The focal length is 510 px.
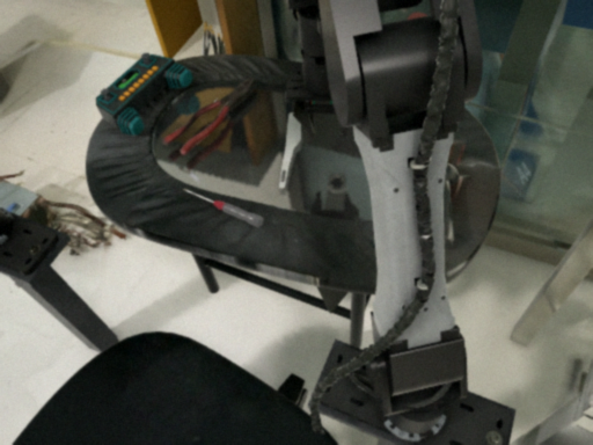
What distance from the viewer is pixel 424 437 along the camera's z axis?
0.53 m

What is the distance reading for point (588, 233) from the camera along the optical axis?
703 mm

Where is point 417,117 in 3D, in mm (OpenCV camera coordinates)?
(87, -75, 364)

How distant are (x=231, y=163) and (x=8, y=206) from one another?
2.360 ft

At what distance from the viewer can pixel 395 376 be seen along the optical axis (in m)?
0.44

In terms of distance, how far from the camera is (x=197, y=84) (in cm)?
90.9

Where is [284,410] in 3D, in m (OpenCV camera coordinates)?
(-0.016, 0.254, 0.682)

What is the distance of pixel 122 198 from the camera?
0.77 metres

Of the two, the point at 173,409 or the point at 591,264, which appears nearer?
the point at 173,409

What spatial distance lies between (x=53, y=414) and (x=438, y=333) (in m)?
0.56

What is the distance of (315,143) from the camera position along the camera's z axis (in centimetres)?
81.5

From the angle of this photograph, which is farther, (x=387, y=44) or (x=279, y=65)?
(x=279, y=65)

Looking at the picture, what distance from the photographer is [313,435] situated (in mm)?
662

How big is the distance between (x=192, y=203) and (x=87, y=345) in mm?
506

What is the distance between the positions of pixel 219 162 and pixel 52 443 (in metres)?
0.46

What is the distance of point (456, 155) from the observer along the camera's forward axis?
0.77 metres

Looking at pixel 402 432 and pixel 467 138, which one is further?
pixel 467 138
